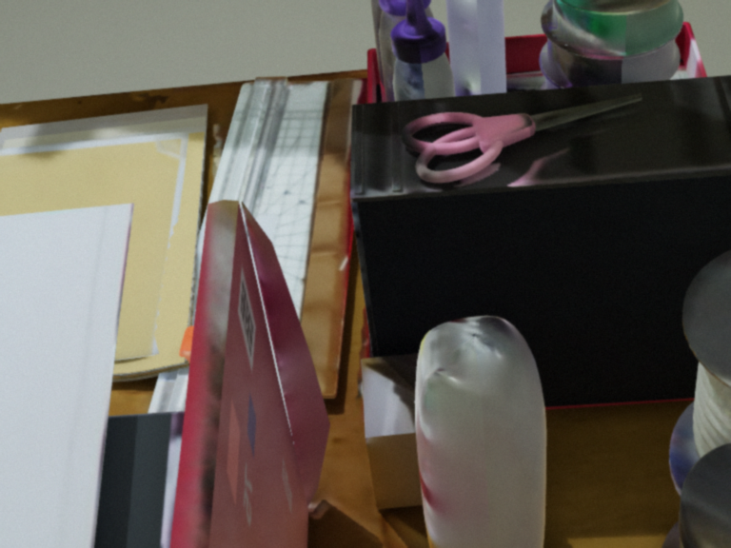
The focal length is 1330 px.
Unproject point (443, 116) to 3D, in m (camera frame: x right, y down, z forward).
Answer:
(0.038, -0.077, 0.650)

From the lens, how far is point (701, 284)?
1.757 feet

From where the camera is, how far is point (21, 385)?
1.794 ft

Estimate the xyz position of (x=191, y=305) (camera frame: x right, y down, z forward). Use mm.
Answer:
(-104, 19, 798)

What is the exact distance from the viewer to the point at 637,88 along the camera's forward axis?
0.661 m

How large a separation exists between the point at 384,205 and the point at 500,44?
0.296 meters

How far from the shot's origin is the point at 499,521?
61.2cm

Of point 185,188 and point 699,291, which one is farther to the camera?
point 185,188

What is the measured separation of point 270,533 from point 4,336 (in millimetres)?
142

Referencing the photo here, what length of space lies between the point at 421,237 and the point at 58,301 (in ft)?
0.572

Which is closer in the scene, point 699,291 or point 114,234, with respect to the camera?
point 699,291

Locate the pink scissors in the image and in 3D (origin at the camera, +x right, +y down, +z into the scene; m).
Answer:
[504, 133], at (0.067, -0.067, 0.635)

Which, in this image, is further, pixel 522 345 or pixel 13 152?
pixel 13 152

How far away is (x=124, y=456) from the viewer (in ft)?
1.774

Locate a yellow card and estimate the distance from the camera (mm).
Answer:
(185, 235), 847 mm

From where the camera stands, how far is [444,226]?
63.5cm

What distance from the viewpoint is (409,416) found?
659 millimetres

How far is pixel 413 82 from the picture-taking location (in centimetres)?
80.2

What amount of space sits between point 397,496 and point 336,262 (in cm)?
18.2

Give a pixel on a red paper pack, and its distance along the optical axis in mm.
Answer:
(271, 484), 579 mm
